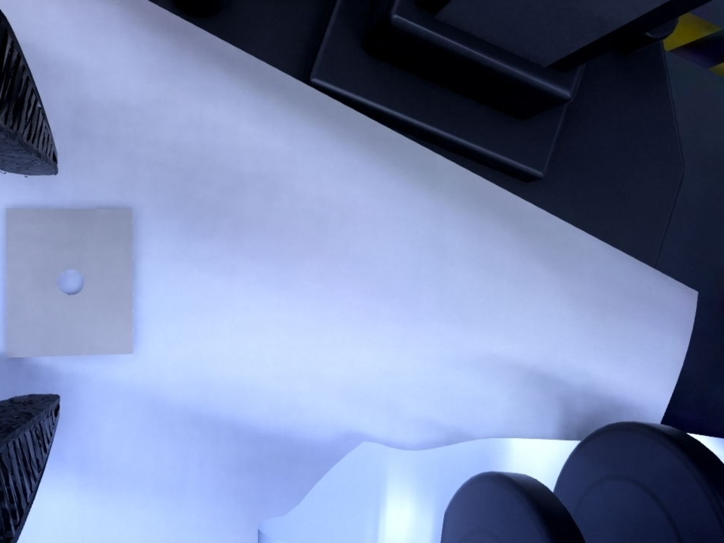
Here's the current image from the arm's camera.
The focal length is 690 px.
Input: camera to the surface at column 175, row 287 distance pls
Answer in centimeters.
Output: Close to 22.1 centimeters.
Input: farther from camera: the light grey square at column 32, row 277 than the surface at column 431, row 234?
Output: no
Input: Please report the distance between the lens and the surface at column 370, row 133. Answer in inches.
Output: It's roughly 9.8 inches from the lens.
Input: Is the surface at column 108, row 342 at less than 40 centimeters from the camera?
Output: yes
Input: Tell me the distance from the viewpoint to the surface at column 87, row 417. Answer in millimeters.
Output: The surface at column 87, row 417 sits about 214 millimeters away.
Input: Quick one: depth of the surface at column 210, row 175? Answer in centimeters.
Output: 22.5 centimeters.
